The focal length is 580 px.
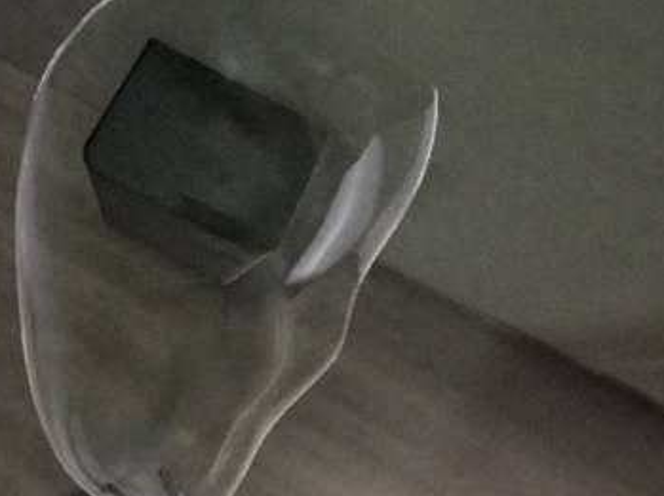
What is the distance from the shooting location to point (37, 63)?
31.0 cm

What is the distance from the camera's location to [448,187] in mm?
256

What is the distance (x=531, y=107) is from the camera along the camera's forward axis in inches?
7.25

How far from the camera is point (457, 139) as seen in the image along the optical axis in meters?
0.217

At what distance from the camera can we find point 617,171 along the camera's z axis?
7.91 inches

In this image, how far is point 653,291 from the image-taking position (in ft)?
0.899

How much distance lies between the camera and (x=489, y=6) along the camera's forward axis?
15.0 cm

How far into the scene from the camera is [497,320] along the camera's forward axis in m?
0.403
